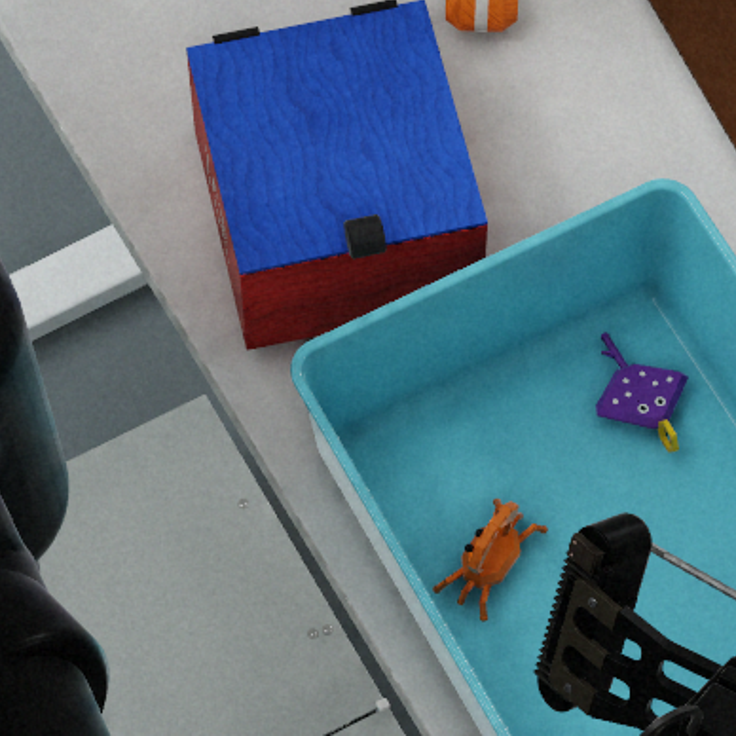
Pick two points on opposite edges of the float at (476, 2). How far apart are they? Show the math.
Actual size ≈ 3.9 cm
Edges: (445, 2), (517, 2)
Size in the image = 517 − 445 = 72 px
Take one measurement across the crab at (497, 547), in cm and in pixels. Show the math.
Actual size ≈ 5.9 cm
Edges: (459, 604), (521, 512)
Size in the image = √((521 − 459)² + (604 − 512)²) = 111 px
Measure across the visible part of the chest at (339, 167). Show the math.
Actual size ≈ 13.6 cm
Edges: (210, 198), (464, 138)
Size in the image = √((464 − 210)² + (198 − 138)²) = 261 px
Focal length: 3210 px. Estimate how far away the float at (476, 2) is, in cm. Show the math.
Distance = focal length × actual size ÷ size in the image = 3210 × 3.9 ÷ 72 = 173.9 cm
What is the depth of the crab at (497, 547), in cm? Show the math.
Distance = focal length × actual size ÷ size in the image = 3210 × 5.9 ÷ 111 = 170.6 cm
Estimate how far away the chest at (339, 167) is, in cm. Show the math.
Distance = focal length × actual size ÷ size in the image = 3210 × 13.6 ÷ 261 = 167.3 cm
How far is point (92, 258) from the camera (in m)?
2.542
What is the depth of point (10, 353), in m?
1.292
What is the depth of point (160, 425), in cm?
239.3
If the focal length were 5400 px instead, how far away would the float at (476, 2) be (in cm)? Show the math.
Distance = focal length × actual size ÷ size in the image = 5400 × 3.9 ÷ 72 = 292.5 cm
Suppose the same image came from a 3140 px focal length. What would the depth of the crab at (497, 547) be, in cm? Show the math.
Distance = focal length × actual size ÷ size in the image = 3140 × 5.9 ÷ 111 = 166.9 cm
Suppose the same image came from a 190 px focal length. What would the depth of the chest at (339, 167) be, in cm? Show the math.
Distance = focal length × actual size ÷ size in the image = 190 × 13.6 ÷ 261 = 9.9 cm
